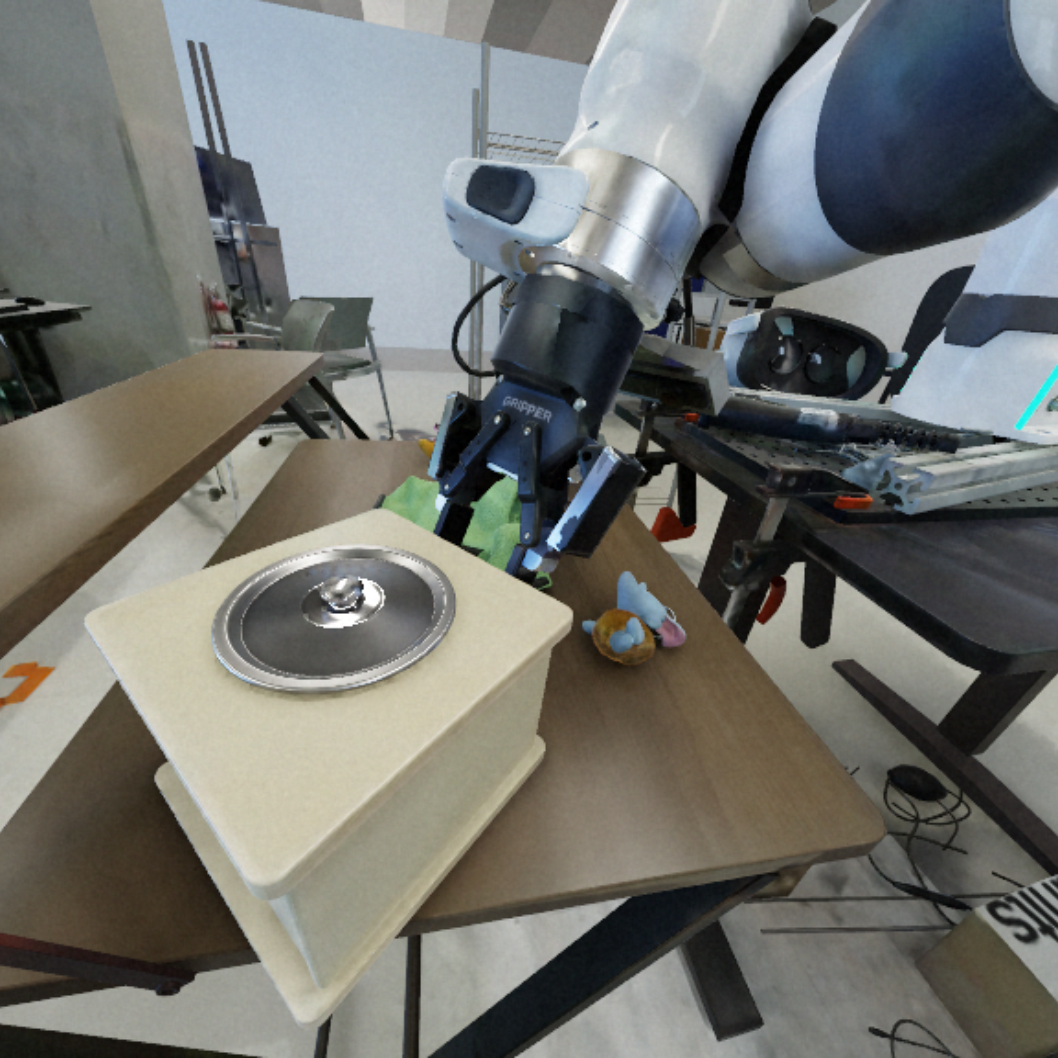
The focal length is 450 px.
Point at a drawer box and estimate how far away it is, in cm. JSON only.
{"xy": [368, 840], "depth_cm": 15.1}
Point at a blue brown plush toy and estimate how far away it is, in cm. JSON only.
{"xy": [638, 612], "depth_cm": 34.9}
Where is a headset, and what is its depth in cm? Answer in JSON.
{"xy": [798, 340], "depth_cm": 65.7}
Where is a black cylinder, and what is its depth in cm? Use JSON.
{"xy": [759, 410], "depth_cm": 53.8}
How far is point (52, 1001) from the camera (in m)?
0.637
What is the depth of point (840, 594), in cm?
168.0
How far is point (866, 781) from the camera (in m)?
1.024
